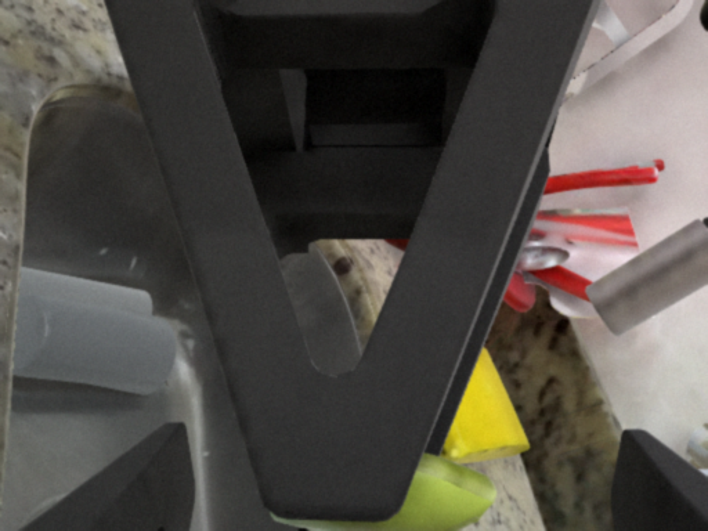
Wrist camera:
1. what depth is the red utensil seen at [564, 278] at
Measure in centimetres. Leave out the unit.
60.2
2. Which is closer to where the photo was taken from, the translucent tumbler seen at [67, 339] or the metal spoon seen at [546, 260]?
translucent tumbler
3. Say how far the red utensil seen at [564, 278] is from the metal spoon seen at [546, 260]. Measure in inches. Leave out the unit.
0.8
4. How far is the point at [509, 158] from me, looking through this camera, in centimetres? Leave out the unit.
9.3
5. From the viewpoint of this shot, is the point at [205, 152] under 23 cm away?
Yes.
